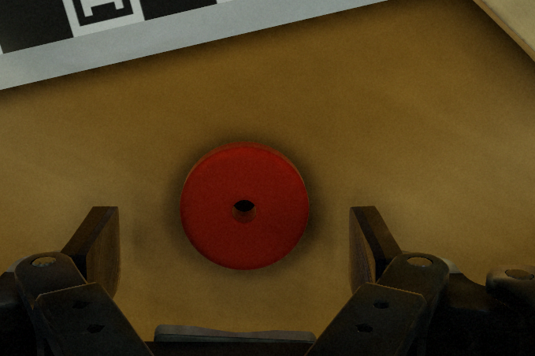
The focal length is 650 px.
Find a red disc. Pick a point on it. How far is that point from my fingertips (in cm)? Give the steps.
Where the fingertips would meet: pixel (235, 234), depth ≈ 19.0 cm
Red disc: pixel (217, 240), depth ≈ 18.7 cm
Ahead = object depth - fingertip depth = 18.7 - 19.0 = -0.3 cm
Right of the fingertips ≈ -0.5 cm
Down from the fingertips ≈ 0.1 cm
Straight-line distance = √(ahead² + right² + down²) = √((-0.3)² + (-0.5)² + 0.1²) = 0.6 cm
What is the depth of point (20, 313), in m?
0.132
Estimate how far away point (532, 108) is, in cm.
18.9
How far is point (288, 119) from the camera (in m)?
0.190
